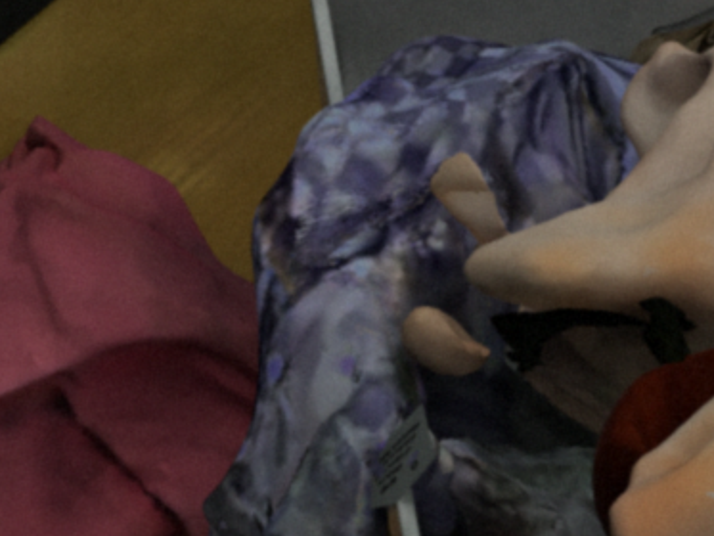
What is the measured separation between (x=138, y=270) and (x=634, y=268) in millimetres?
243

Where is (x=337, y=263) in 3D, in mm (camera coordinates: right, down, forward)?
(-6, -2, 1027)

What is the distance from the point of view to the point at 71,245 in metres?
1.15

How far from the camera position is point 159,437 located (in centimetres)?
114.9

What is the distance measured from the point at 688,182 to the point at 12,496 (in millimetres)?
303

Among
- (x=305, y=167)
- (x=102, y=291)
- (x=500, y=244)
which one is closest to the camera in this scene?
(x=500, y=244)

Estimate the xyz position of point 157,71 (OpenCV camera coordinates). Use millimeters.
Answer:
(-81, -80, 1325)

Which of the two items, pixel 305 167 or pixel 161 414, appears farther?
pixel 161 414

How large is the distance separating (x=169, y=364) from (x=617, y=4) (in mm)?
259

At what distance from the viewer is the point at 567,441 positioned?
1.06 meters

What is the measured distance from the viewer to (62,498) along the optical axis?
1.16 metres

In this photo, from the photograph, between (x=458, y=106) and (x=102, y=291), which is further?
(x=102, y=291)

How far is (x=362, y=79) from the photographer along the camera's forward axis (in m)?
1.29

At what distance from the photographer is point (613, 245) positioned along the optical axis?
0.96 metres

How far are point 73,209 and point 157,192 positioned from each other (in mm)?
59

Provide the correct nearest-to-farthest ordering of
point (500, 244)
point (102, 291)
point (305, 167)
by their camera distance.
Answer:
point (500, 244) < point (305, 167) < point (102, 291)

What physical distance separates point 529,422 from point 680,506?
6.85 inches

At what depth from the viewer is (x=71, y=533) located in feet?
3.77

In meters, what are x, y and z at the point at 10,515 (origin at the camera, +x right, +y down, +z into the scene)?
(-0.123, 0.088, 1.157)

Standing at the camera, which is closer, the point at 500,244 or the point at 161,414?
the point at 500,244

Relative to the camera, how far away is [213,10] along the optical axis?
4.422 feet

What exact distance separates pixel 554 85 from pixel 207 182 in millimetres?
242

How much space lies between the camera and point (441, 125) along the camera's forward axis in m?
1.06
